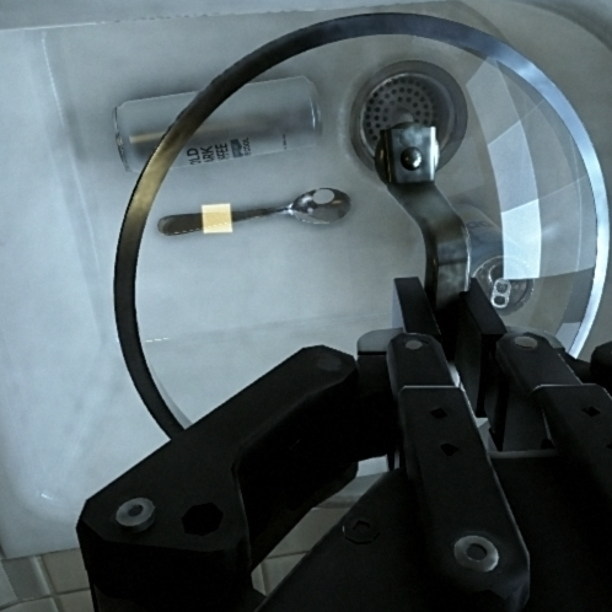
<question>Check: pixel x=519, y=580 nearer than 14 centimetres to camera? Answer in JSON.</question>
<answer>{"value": true}</answer>
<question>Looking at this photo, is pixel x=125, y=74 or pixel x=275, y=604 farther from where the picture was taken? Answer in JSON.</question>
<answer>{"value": "pixel x=125, y=74"}</answer>
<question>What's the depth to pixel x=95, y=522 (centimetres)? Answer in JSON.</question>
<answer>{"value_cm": 8.7}</answer>
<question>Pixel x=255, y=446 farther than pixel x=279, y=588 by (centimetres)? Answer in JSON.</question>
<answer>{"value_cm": 2.2}</answer>
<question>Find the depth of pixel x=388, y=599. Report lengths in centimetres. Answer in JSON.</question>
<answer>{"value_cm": 7.7}</answer>
